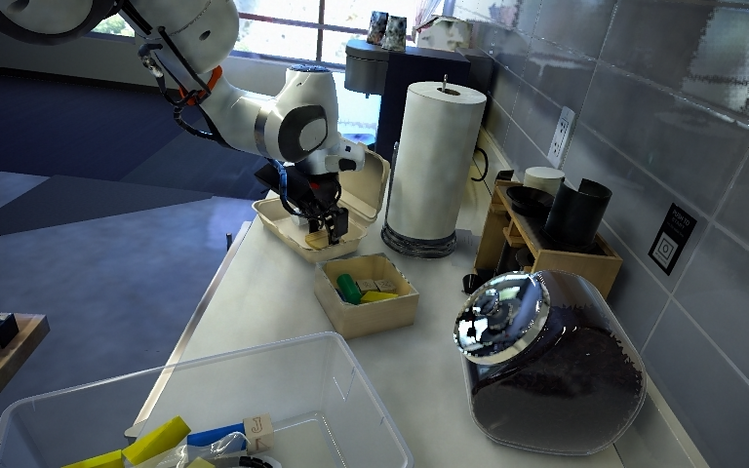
### How far does the white paper towel roll near x=440, y=120 extend at its longest? Measure in cm.
close to 30.5 centimetres

### Could you tell me whether the white paper towel roll near x=440, y=120 would fit into a gap 10 centimetres wide? (Y/N)
N

### Of the two, the mottled container near x=393, y=42 and the jar near x=566, y=415, which is closest to the camera?
Should be the jar.

